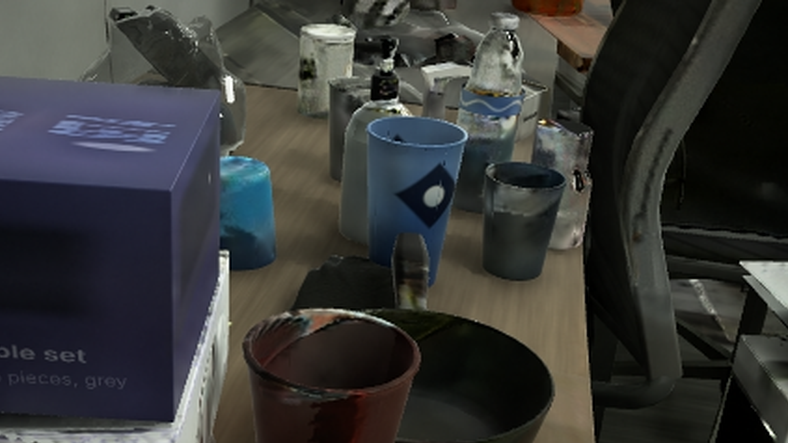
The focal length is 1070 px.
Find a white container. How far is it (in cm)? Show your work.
Location: (330, 60)
Edges: (323, 118), (328, 24)
Apparent span = √((328 − 323)² + (118 − 24)²) = 94 px
Real span ≈ 12.2 cm
Depth = focal length × real span / apparent span = 1070 × 12.2 / 94 = 138.9 cm
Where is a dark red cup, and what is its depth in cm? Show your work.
Location: (323, 440)
Edges: (253, 422), (400, 422)
Apparent span = 400 − 253 = 147 px
Real span ≈ 7.6 cm
Depth = focal length × real span / apparent span = 1070 × 7.6 / 147 = 55.3 cm
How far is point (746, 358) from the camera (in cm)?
137.6
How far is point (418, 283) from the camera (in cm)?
80.0
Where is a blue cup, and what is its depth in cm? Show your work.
Location: (408, 164)
Edges: (387, 265), (420, 117)
Apparent span = √((420 − 387)² + (265 − 117)²) = 152 px
Real span ≈ 13.5 cm
Depth = focal length × real span / apparent span = 1070 × 13.5 / 152 = 95.0 cm
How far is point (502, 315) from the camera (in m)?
0.90
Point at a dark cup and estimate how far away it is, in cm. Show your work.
Location: (524, 239)
Edges: (521, 280), (525, 162)
Apparent span = √((525 − 521)² + (280 − 162)²) = 118 px
Real span ≈ 11.1 cm
Depth = focal length × real span / apparent span = 1070 × 11.1 / 118 = 100.7 cm
